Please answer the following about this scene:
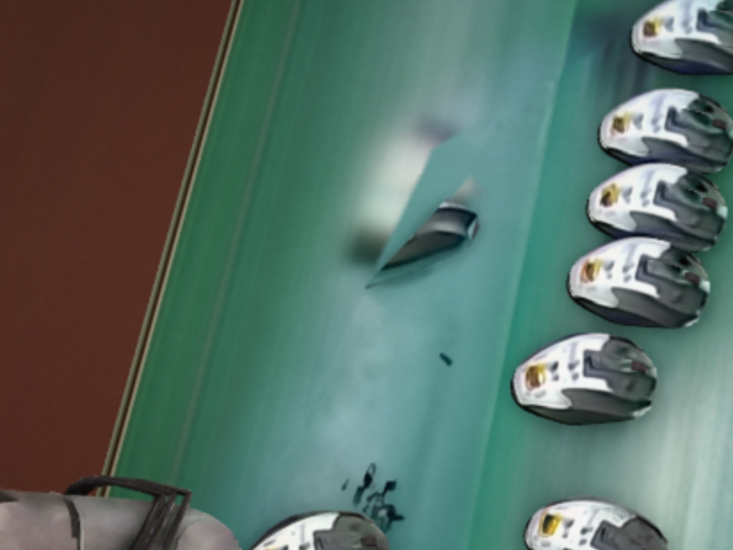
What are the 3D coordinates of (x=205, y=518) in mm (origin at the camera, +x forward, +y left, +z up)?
(2040, 118, -178)

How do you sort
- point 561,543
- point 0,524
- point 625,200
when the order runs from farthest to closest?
1. point 625,200
2. point 561,543
3. point 0,524

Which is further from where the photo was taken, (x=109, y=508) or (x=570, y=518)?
(x=570, y=518)

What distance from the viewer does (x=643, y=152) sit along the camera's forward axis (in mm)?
2404

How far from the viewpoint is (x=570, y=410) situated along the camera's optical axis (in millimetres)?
2273

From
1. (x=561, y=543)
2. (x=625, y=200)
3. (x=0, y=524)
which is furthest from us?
(x=625, y=200)

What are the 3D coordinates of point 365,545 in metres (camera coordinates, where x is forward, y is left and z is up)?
(2.205, 0.001, -0.213)

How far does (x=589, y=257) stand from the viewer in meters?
2.355

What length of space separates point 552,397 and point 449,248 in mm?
179

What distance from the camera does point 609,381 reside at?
2272mm

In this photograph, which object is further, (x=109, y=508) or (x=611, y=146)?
(x=611, y=146)

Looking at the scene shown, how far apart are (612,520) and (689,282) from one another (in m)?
0.236

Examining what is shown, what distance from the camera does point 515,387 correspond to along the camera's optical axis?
7.558 ft

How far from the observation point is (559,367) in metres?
2.280

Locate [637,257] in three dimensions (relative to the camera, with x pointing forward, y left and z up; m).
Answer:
(2.330, -0.226, 0.015)

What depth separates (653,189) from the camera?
236.5 cm

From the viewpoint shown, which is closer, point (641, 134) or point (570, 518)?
point (570, 518)

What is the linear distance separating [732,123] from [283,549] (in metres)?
0.559

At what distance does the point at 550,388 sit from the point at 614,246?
14.9 cm

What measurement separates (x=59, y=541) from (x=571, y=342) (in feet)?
1.750

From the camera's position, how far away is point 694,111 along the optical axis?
240.4cm

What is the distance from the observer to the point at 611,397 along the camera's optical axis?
226.9 centimetres

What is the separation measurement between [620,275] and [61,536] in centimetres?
59.5
